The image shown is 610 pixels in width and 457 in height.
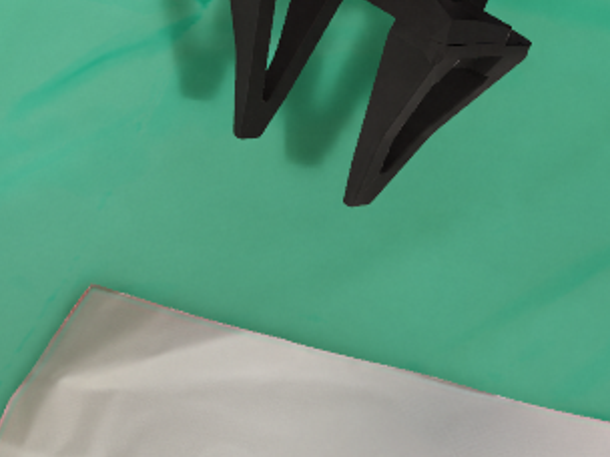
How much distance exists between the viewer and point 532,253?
4.090 ft

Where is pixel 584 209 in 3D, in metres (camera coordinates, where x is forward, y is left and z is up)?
(1.258, -0.103, 0.007)

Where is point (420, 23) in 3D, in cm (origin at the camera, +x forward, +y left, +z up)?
(111.5, -3.8, 6.7)

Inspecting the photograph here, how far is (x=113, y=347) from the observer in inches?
48.19

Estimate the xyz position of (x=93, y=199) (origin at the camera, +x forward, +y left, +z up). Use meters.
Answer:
(1.272, 0.079, 0.011)

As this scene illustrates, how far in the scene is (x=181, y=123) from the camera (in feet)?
4.240

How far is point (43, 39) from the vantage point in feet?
4.335

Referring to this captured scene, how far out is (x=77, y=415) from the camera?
120.7 cm

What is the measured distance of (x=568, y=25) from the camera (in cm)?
130.9

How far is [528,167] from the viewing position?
1.271m

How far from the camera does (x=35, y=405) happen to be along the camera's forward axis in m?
1.210

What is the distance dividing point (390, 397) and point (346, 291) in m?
0.053

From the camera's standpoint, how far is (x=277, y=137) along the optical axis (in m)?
1.286

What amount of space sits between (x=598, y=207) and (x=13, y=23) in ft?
0.799
